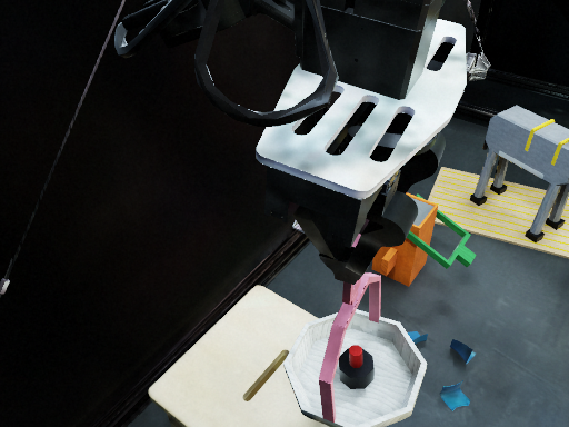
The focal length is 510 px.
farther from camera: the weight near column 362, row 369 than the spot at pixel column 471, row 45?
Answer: no
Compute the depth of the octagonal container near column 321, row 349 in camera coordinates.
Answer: 383 mm
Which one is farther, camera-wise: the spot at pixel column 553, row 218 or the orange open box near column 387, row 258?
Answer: the spot at pixel column 553, row 218
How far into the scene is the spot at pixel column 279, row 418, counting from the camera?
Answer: 412 mm
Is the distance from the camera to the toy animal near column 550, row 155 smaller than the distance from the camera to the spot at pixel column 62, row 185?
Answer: no
